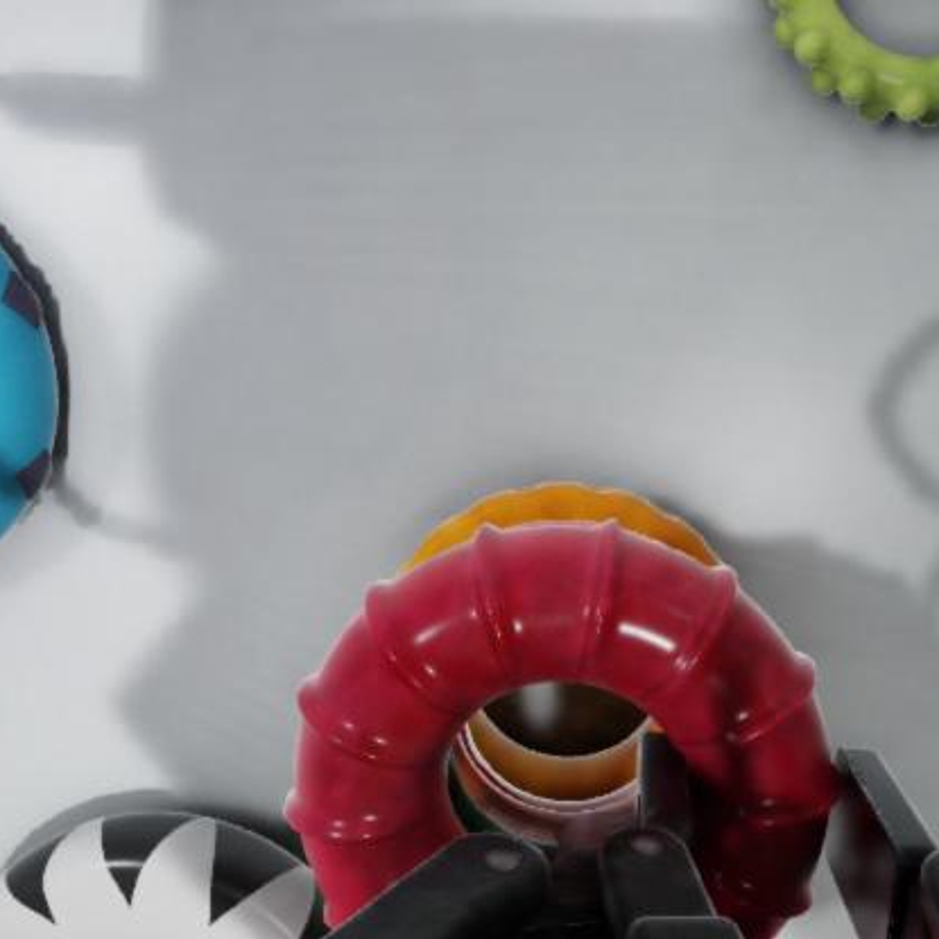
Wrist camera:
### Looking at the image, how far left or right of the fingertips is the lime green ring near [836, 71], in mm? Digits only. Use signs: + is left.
-20

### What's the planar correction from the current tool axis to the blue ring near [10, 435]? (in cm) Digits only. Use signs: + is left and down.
[15.1, -6.0]

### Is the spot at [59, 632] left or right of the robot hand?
left

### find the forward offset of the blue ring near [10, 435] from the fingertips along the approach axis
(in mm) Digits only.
38

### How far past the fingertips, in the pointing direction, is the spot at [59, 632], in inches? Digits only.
2.4

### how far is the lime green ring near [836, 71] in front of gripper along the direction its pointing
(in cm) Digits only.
4.9

